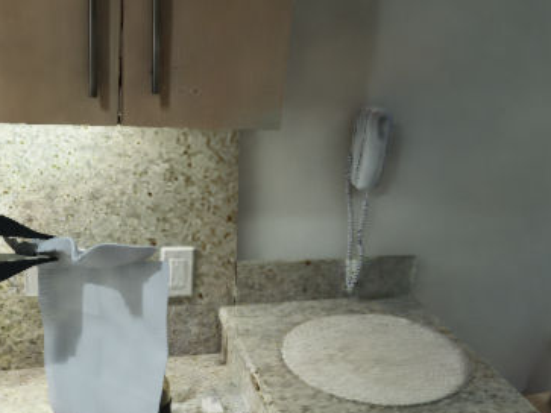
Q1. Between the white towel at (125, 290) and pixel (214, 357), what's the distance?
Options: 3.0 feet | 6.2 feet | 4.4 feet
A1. 3.0 feet

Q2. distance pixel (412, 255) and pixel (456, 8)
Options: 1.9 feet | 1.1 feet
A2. 1.9 feet

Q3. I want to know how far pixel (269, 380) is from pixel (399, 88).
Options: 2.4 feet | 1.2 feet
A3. 2.4 feet

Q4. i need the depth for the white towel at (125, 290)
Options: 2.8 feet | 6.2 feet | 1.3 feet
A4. 2.8 feet

